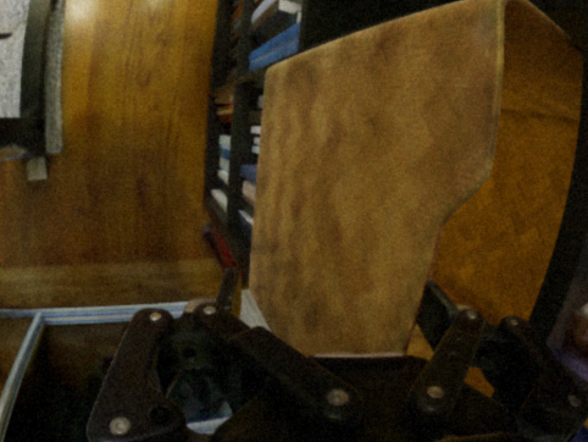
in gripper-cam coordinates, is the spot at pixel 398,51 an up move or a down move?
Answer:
Go up to aim at the spot at pixel 398,51.
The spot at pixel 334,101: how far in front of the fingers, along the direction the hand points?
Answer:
Looks like 0.083m.
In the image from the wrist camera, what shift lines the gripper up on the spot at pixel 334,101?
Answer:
0.014m right and 0.094m up to line up with the spot at pixel 334,101.
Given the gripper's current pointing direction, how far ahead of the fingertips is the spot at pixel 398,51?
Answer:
0.018m in the pointing direction.
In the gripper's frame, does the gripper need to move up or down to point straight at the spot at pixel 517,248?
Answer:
For pointing at the spot at pixel 517,248, the required vertical shift in the gripper's frame is down.
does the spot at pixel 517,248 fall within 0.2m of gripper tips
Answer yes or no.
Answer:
No
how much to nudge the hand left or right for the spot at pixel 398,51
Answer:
For the spot at pixel 398,51: 0.037m right.
